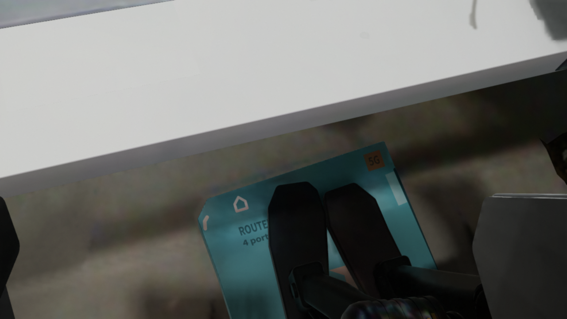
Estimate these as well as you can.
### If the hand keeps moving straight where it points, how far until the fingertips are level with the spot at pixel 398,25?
9.7 inches

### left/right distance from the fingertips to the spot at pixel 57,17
4.2 inches left

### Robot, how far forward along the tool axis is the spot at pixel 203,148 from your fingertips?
7.6 inches

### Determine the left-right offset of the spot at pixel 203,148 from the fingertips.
1.4 inches left

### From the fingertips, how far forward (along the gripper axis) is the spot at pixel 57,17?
9.1 inches

